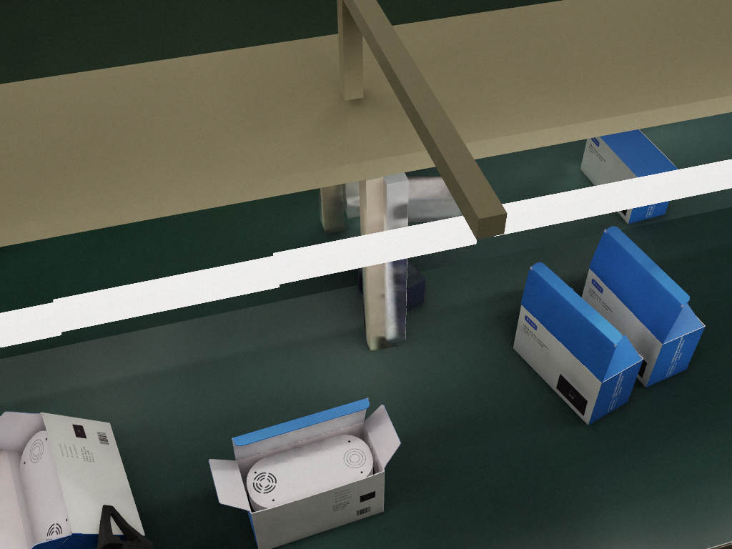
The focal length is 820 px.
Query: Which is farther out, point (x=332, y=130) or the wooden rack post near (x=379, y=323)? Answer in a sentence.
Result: The wooden rack post near (x=379, y=323) is the more distant one.
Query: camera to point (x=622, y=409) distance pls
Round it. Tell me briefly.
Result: Around 4 feet.
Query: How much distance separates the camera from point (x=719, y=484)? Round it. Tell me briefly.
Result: Roughly 4 feet.
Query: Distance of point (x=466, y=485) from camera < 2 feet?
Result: no
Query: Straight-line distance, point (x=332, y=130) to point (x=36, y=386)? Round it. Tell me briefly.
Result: Best guess: 2 feet.
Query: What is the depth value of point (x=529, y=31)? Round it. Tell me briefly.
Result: Looks like 4 feet.
